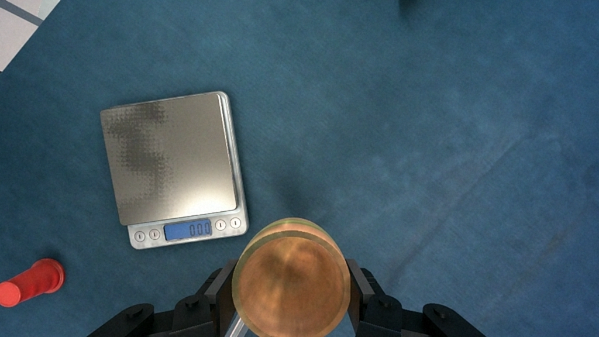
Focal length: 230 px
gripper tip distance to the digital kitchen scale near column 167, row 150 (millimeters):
140
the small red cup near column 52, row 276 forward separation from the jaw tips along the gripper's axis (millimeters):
70
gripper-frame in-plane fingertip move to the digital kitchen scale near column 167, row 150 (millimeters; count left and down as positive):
[104, -74]
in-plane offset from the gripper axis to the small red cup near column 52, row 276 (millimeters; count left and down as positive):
[214, 37]
